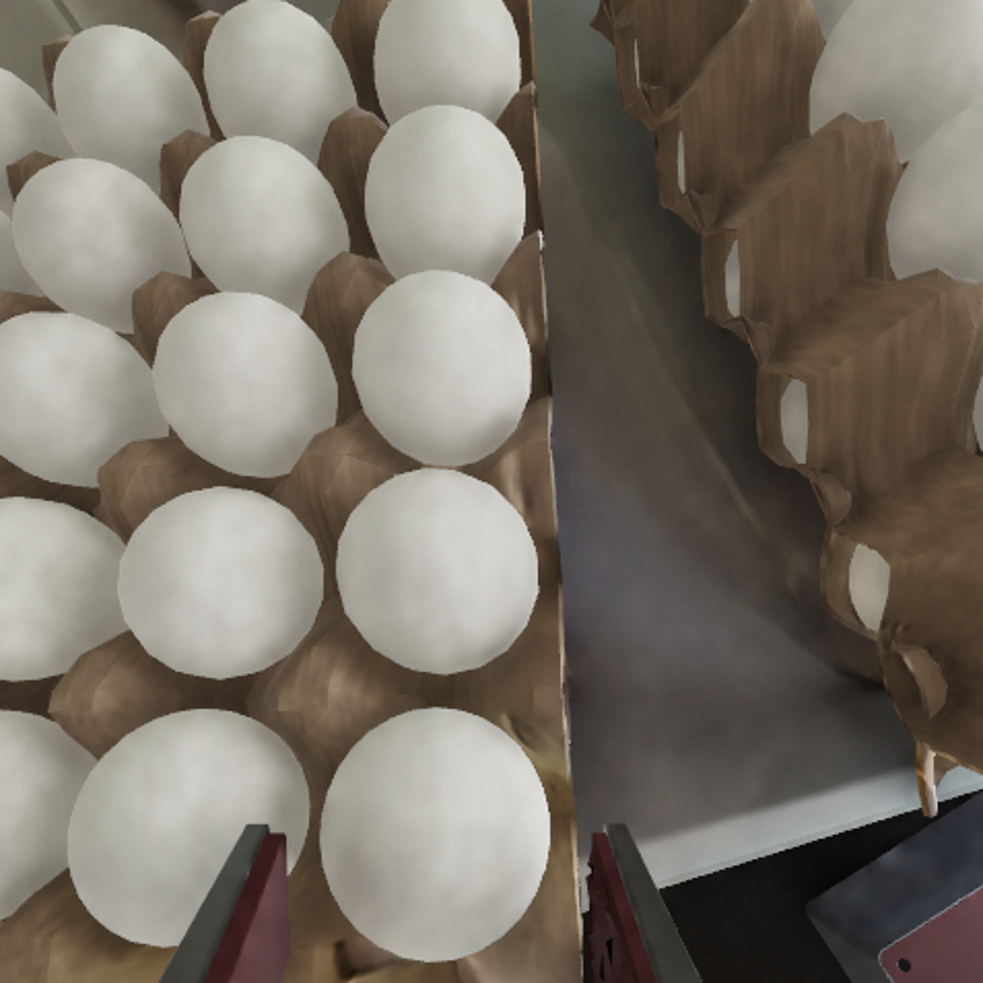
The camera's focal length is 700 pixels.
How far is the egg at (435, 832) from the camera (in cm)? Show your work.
Actual size: about 4.0 cm
Edges: (348, 920), (521, 748)
Size in the image = sqrt((521 - 348)^2 + (920 - 748)^2) = 244 px
Distance from the camera = focal length * actual size / size in the image = 700 * 4.0 / 244 = 11.5 cm
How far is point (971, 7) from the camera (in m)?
0.157
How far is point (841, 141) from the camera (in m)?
0.165
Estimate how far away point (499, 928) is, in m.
0.115
